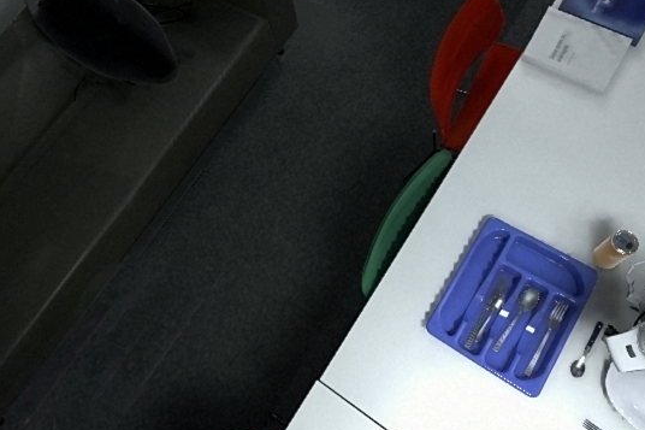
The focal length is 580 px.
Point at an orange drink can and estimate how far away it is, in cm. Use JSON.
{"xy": [619, 241], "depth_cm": 133.2}
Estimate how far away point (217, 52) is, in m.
2.353
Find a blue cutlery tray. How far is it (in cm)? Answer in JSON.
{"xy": [561, 277], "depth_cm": 145.9}
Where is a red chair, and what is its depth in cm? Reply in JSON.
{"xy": [454, 51], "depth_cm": 185.2}
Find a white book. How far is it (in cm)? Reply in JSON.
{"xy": [592, 52], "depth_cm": 164.6}
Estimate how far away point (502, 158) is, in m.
1.610
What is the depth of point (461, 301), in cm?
148.3
